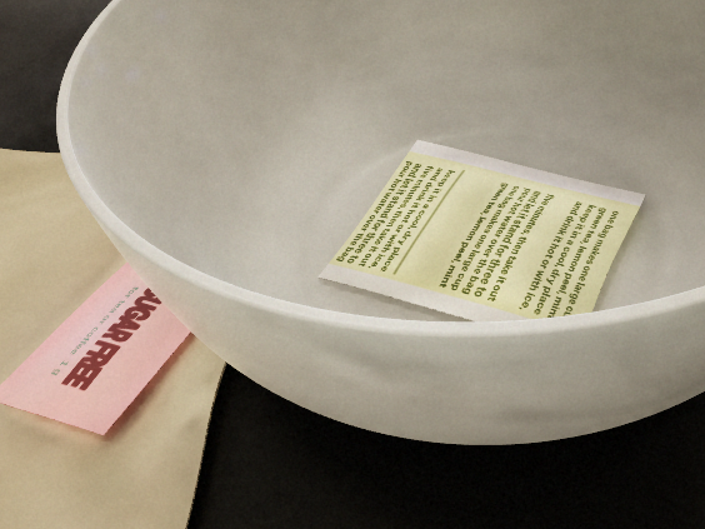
From this vantage point, how far off is the pink sweetener packet near (x=105, y=369)? Report lengths in centimetres. Number only.
Answer:
20.5
In three-dimensional space, how far apart are the yellow paper packet near (x=479, y=249) and pixel (x=405, y=174)? Report lengths in centimetres. Number only.
Answer:
3.7
Pick the nearer of pixel (x=30, y=23) and pixel (x=240, y=369).
Answer:
pixel (x=240, y=369)
Distance between the pink sweetener packet near (x=105, y=369) and pixel (x=605, y=450) please
Report lengths in centimetres. Number only.
Answer:
11.3
Guess how far the yellow paper packet near (x=479, y=249) is from the lens. Report lengths in centimetres. Number only.
Answer:
20.9
Depth to pixel (x=529, y=179), please. Report lengths in centimetres. Number only.
Answer:
22.7
Depth to pixel (x=511, y=50), please. Report lengths in centimetres. Number only.
Answer:
25.4
